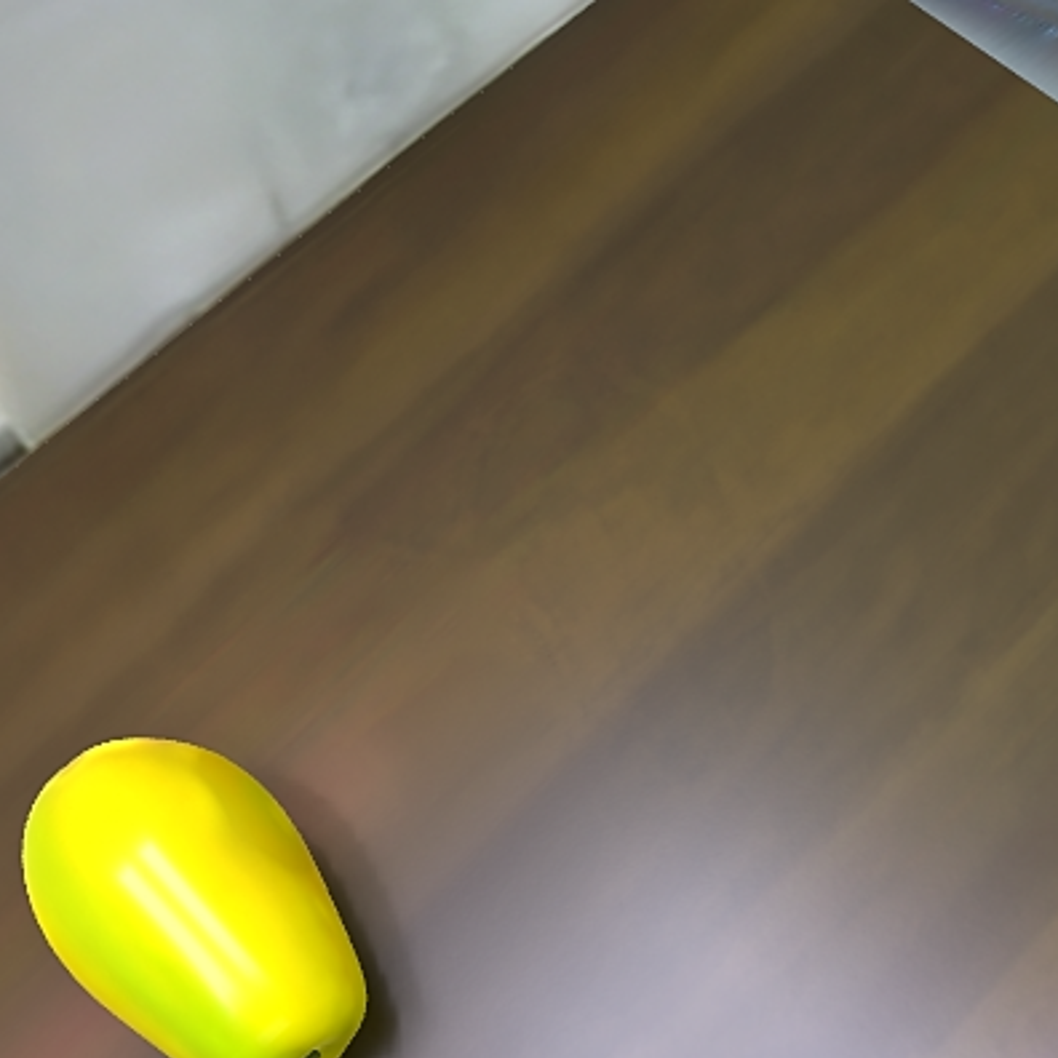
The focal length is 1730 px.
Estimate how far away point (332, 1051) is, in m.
0.45
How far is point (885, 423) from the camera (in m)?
0.53
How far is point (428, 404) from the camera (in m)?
0.56
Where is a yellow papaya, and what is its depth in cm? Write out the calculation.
Position in the image: (148, 856)
Opposite edges: (58, 773), (340, 1055)
Size in the image = sqrt((340 - 58)^2 + (1055 - 773)^2) = 399 px
Real size: about 10.5 cm
Depth = focal length * real size / size in the image = 1730 * 10.5 / 399 = 45.5 cm
